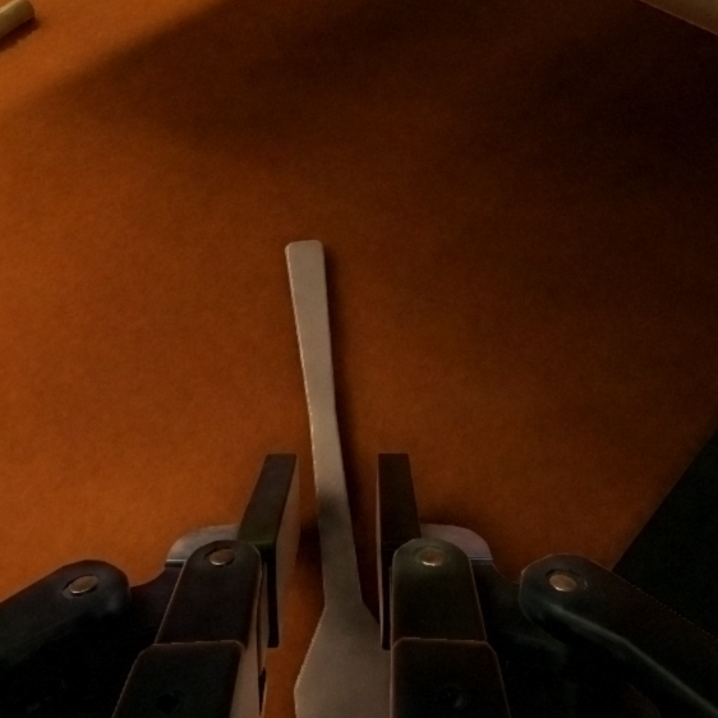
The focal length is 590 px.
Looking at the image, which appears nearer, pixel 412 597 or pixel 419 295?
pixel 412 597

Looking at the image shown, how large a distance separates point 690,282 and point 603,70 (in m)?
0.100

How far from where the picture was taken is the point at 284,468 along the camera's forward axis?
126mm

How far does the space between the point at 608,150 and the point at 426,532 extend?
0.522 feet

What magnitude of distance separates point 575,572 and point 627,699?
0.057 ft

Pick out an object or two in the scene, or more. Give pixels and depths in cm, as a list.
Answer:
- beige utensil (345, 677): 12.2 cm

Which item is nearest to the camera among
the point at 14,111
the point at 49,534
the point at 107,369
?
the point at 49,534

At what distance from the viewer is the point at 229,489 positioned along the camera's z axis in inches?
5.78

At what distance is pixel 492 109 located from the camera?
0.699ft

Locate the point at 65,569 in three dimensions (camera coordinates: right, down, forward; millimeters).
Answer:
(-44, 31, 90)

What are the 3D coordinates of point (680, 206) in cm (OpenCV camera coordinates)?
(10.4, -5.0, 19.0)

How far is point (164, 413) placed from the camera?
0.514 feet

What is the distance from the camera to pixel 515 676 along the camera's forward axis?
8.6 cm

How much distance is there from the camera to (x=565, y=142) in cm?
20.5

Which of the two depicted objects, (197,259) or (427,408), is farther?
(197,259)

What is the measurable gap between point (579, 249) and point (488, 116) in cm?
6.5

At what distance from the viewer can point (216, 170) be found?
0.654ft

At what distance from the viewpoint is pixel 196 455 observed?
0.496ft
